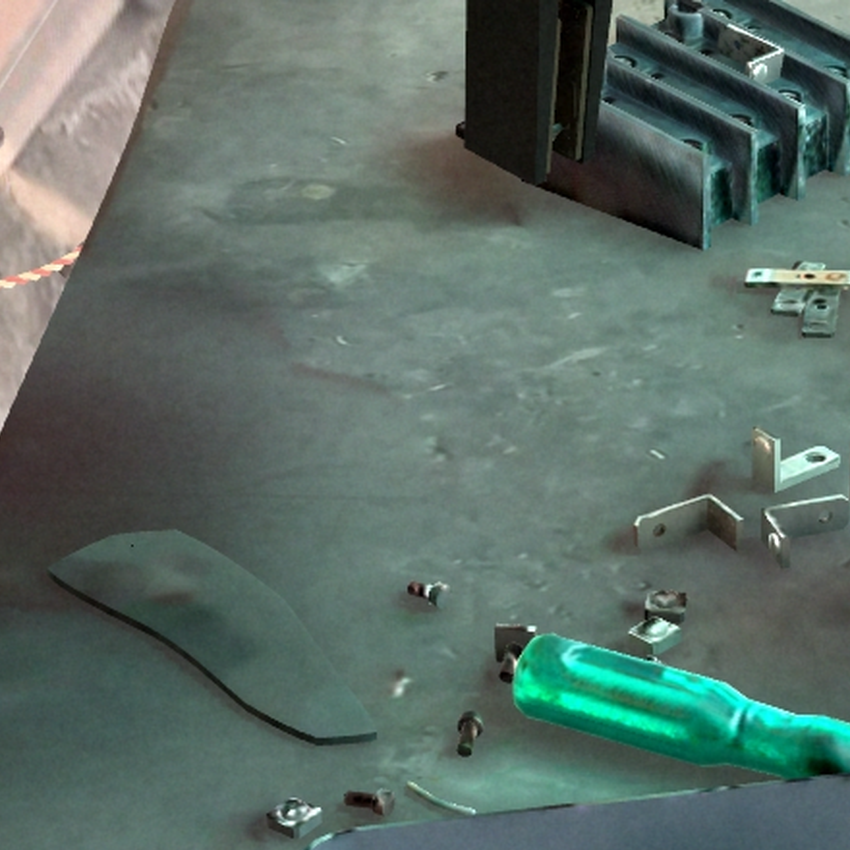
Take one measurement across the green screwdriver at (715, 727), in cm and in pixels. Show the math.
True span ≈ 1.9 cm
Endpoints: (705, 766), (728, 686)
Span in pixels = √((728 − 705)² + (766 − 686)²) = 83 px
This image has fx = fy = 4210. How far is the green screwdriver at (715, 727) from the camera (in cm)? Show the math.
Depth = focal length × true span / span in pixels = 4210 × 1.9 / 83 = 96.4 cm
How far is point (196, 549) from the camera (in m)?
1.045
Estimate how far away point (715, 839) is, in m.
0.845
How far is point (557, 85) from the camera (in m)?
1.086
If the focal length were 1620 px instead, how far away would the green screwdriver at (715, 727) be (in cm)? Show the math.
Depth = focal length × true span / span in pixels = 1620 × 1.9 / 83 = 37.1 cm
